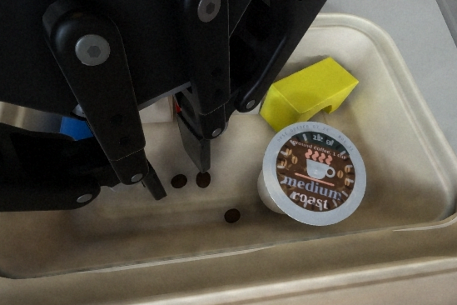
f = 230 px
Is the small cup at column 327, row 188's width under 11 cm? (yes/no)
Yes
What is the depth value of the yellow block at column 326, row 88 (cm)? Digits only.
15.7
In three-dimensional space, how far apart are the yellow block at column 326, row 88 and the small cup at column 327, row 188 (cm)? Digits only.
8.1
